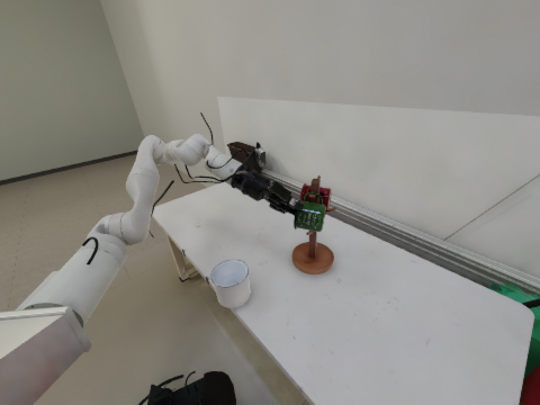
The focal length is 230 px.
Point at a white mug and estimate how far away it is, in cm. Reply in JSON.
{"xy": [234, 275], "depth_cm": 75.0}
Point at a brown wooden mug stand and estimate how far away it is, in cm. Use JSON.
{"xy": [308, 252], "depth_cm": 81.2}
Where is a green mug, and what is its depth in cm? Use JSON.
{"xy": [308, 221], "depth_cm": 64.7}
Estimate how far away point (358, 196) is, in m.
1.182
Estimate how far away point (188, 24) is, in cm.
177.1
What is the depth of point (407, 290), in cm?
70.3
